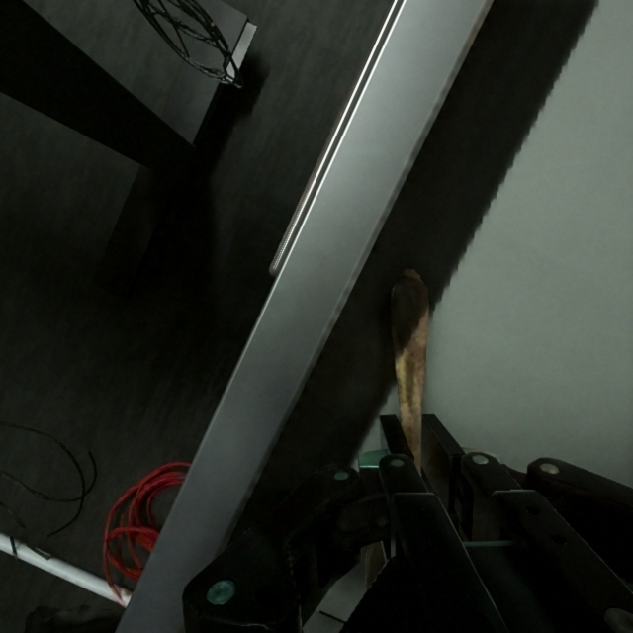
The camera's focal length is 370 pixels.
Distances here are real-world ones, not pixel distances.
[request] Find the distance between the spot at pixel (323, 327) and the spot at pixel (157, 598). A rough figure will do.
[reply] 9cm
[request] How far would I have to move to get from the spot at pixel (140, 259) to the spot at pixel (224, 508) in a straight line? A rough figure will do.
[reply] 79cm
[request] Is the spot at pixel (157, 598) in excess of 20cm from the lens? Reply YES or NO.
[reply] NO
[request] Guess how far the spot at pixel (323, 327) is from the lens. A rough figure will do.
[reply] 9cm
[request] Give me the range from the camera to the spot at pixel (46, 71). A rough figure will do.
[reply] 38cm
